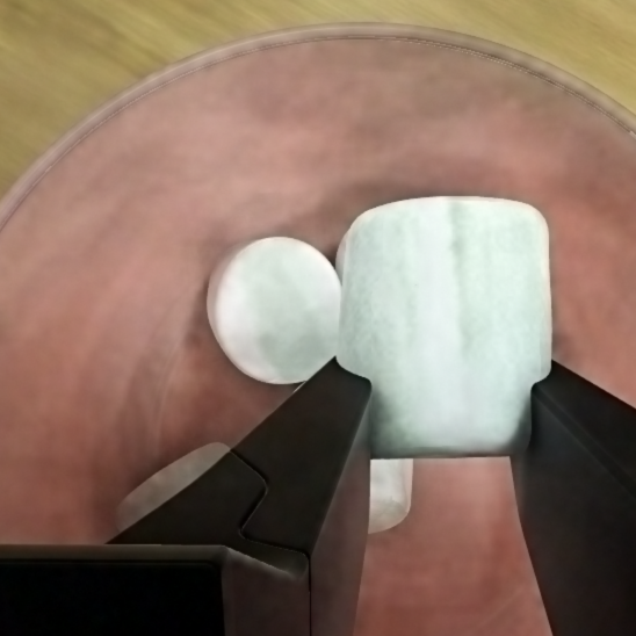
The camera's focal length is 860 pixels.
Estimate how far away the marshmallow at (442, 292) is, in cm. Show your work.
Actual size ≈ 2.9 cm
Edge pixels: (441, 196), (445, 458)
Size in the image = sqrt((445 - 441)^2 + (458 - 196)^2) = 262 px
Distance from the camera = focal length * actual size / size in the image = 860 * 2.9 / 262 = 9.5 cm
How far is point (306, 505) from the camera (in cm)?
6.7
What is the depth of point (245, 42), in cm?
12.9
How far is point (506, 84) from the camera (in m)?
0.137
